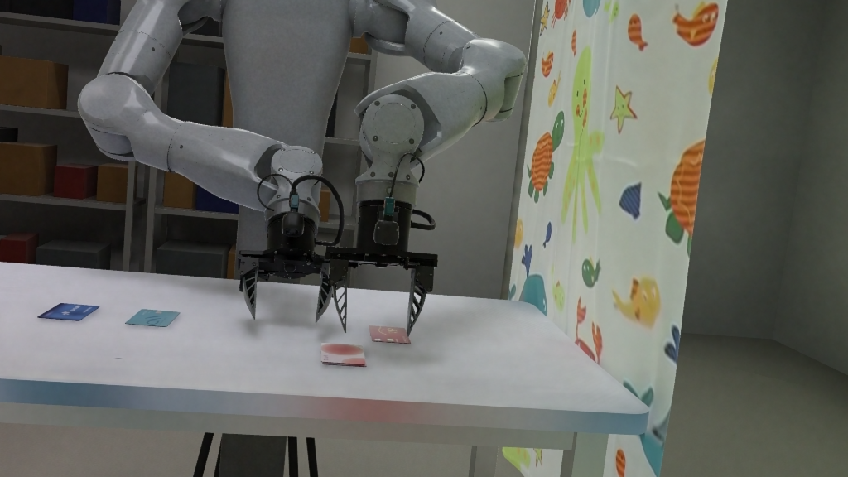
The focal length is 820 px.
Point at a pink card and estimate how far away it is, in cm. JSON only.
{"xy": [358, 358], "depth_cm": 102.1}
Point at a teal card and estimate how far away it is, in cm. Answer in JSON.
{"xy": [169, 317], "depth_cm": 113.0}
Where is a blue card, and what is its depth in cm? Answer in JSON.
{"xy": [84, 310], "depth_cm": 111.8}
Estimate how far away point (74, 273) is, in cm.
135.5
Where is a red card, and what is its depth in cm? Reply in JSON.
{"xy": [401, 334], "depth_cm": 116.8}
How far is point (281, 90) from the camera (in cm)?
143.1
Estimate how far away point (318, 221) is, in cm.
121.1
